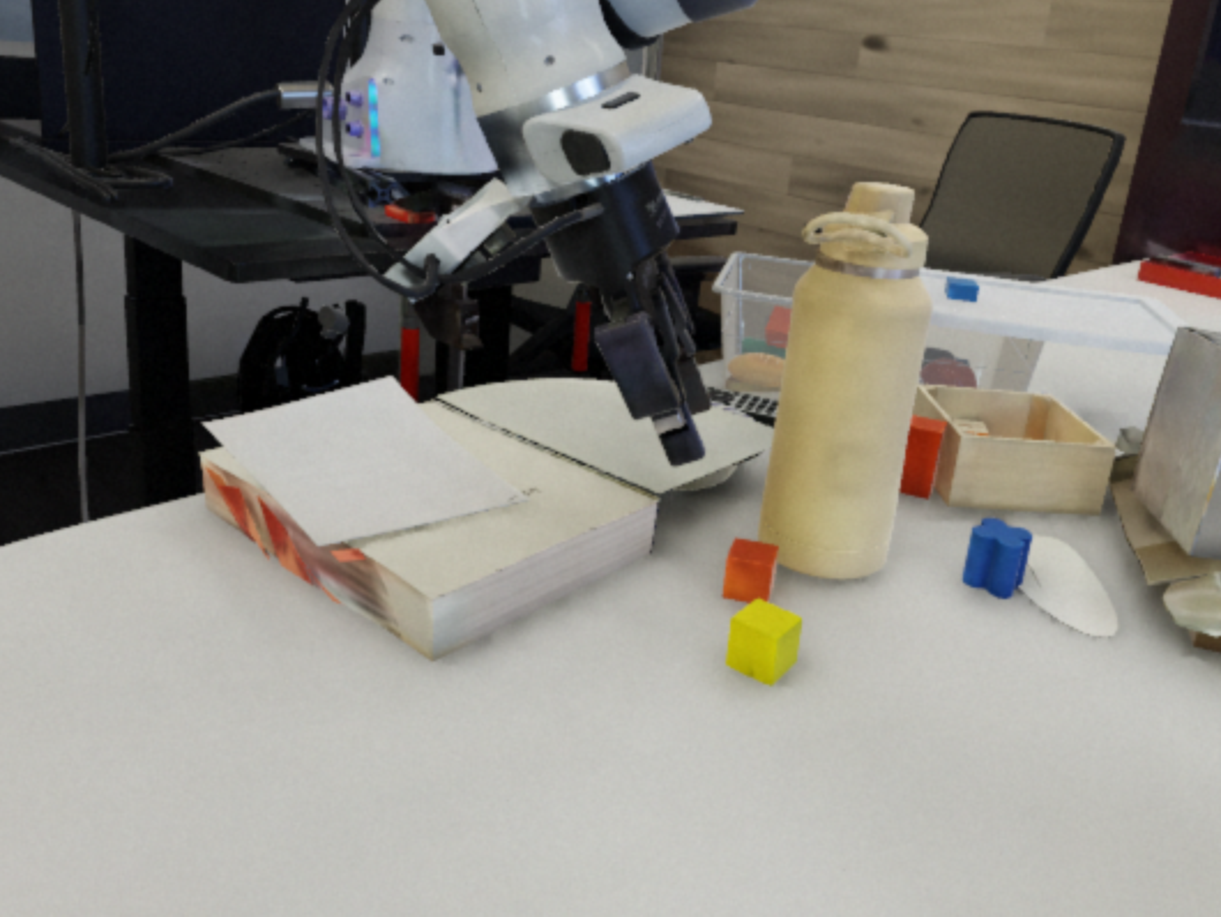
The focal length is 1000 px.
To grasp the water bottle located at x=862, y=420, the gripper must open about 0.088m.
Measured along its longest side, the water bottle located at x=862, y=420 is about 0.209m.
Of the white paper located at x=367, y=464 and the cream open book, the more distant from the viewpoint is the white paper.
From where the picture was taken, the water bottle located at x=862, y=420 is about 0.640m away.
